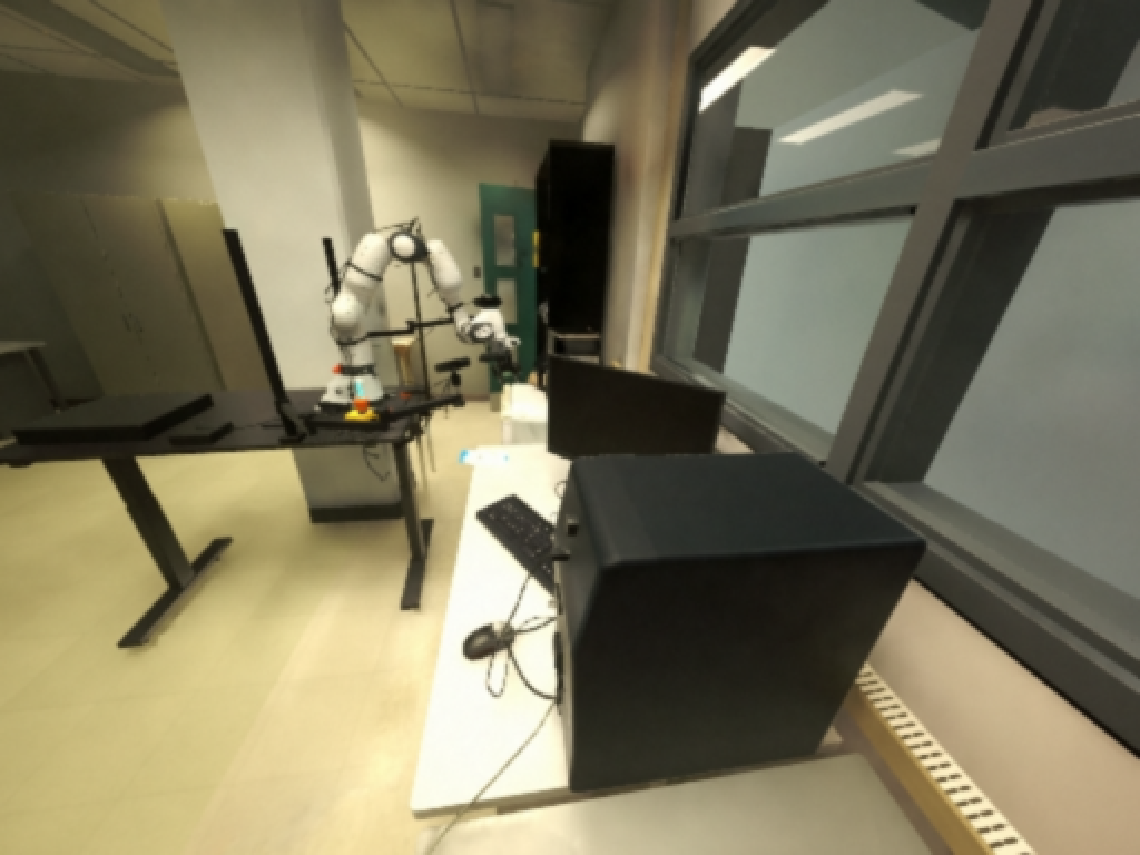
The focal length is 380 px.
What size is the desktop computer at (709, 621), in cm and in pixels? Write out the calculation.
Actual size ≈ 46.5 cm
Edge pixels: (554, 626), (890, 616)
Size in the image = √((890 - 554)² + (626 - 616)²) = 336 px
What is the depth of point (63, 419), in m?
1.247
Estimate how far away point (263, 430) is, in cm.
134.9
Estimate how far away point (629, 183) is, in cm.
163.0
